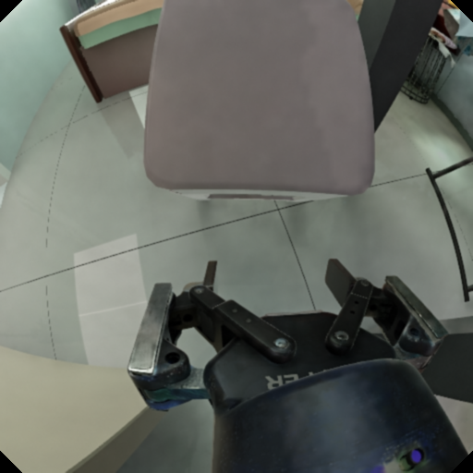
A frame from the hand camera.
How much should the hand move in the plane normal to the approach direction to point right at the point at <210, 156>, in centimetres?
Left 5.4cm, up 8.4cm.
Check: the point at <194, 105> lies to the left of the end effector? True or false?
True.
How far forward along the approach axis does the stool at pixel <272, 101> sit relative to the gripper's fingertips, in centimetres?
About 6.3cm.
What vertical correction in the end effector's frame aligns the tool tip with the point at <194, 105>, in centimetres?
Up 13.8cm.
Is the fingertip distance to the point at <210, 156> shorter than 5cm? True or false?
False.
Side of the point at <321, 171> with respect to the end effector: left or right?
Right.
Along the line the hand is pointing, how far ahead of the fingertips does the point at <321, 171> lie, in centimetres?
About 5.4cm.
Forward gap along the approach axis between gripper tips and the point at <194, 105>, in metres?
About 0.064m.
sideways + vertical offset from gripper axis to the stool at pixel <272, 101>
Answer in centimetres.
Right 0.8cm, up 14.3cm.
